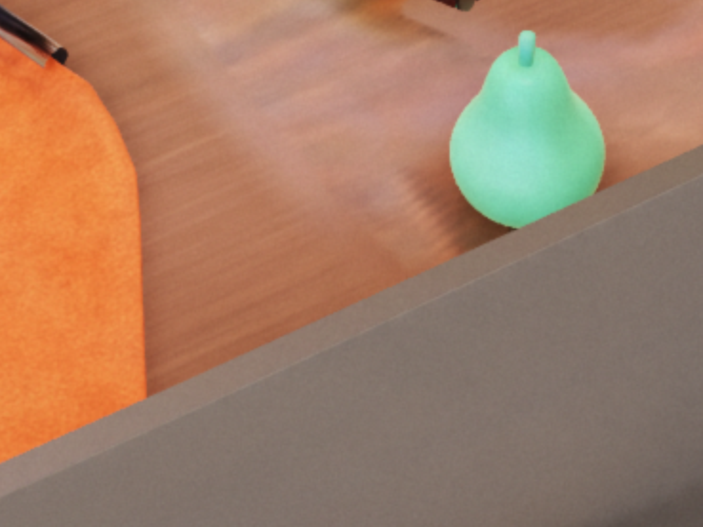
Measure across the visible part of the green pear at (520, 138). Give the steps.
Real size ≈ 3.9 cm
Edge pixels: (456, 182), (579, 98)
Size in pixels = √((579 − 456)² + (182 − 98)²) = 149 px
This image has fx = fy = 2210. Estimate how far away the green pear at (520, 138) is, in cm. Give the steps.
Depth = focal length × real size / size in pixels = 2210 × 3.9 / 149 = 57.8 cm
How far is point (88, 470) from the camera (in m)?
0.358
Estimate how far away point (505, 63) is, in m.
0.563
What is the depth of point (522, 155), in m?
0.570
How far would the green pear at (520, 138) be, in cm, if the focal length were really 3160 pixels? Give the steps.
Depth = focal length × real size / size in pixels = 3160 × 3.9 / 149 = 82.7 cm
